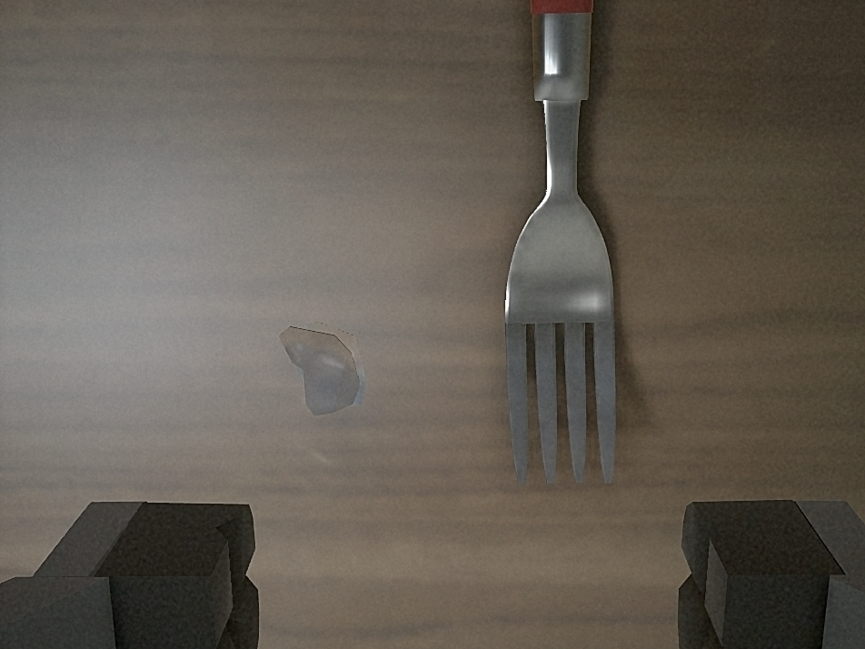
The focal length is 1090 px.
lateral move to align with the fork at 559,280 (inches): right: 0.8
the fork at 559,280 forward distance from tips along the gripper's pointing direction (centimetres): 14.3
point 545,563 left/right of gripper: right
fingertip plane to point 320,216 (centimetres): 14.6
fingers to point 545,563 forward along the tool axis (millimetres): 146
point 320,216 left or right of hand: left
